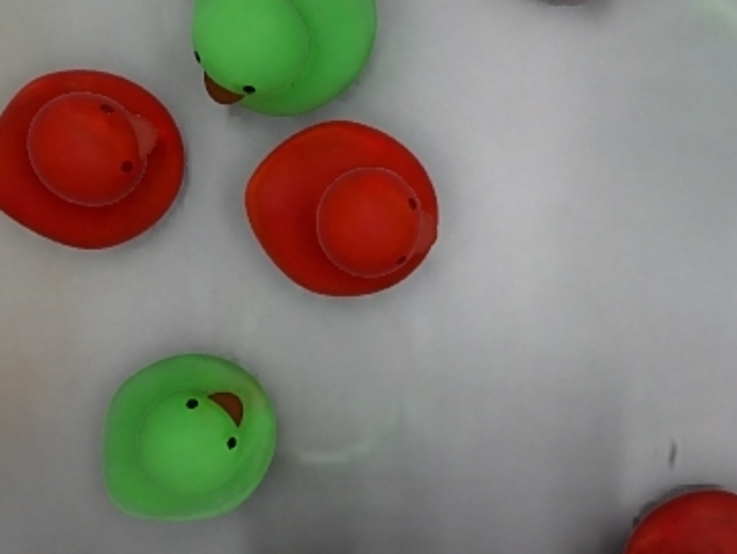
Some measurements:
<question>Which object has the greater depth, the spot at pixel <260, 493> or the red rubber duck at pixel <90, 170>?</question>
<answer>The spot at pixel <260, 493></answer>
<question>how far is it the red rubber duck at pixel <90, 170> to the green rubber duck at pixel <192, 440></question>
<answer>7.1 centimetres</answer>
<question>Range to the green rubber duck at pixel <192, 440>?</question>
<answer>22.1 centimetres</answer>
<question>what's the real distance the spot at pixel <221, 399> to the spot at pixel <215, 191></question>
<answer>6.2 centimetres</answer>
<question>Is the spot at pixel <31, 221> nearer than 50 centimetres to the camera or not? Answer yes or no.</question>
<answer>Yes</answer>
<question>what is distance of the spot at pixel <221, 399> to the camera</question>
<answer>23.0 centimetres</answer>
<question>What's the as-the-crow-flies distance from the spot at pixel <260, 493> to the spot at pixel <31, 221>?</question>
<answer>10.3 centimetres</answer>
